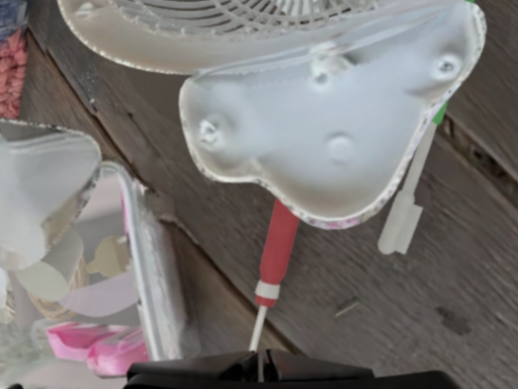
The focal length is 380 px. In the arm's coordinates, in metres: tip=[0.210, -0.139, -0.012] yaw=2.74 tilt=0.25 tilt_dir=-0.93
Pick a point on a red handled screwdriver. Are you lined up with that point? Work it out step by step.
Red handled screwdriver: pixel (282, 220)
Going straight down, the gripper lands at: (288, 337)
Gap right in the image ≈ -0.001 m
Gap up in the image ≈ 0.063 m
Image right, in the arm's axes = (cos(yaw), sin(yaw)) = (cos(2.74), sin(2.74)) = (-0.920, 0.391)
Image up, in the arm's axes = (-sin(yaw), cos(yaw)) = (-0.391, -0.920)
Move = gap right · image right + gap up · image up = -0.001 · (-0.920, 0.391) + 0.063 · (-0.391, -0.920) = (-0.024, -0.058) m
New position = tip + move = (0.210, -0.139) + (-0.024, -0.058) = (0.186, -0.197) m
Distance to move = √((-0.024)² + (-0.058)²) = 0.063 m
Lined up (within 0.02 m)? 0.063 ≥ 0.02, so no
